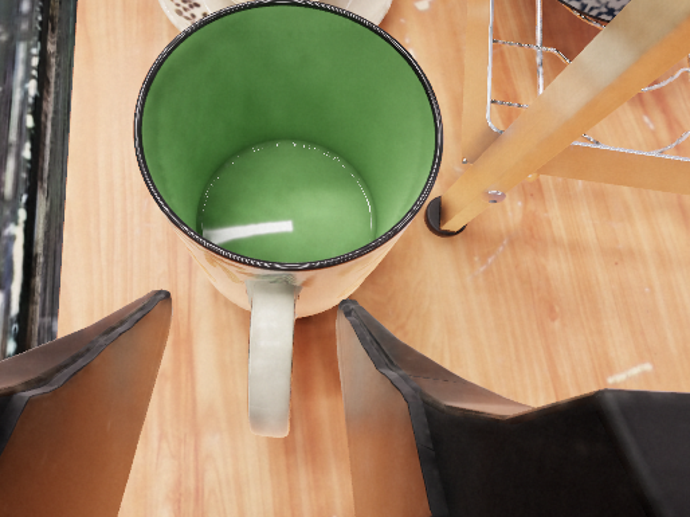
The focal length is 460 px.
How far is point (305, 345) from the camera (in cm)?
23.7
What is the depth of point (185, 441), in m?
0.222
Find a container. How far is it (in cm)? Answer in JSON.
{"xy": [310, 143], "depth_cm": 25.8}
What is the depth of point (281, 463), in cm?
22.0
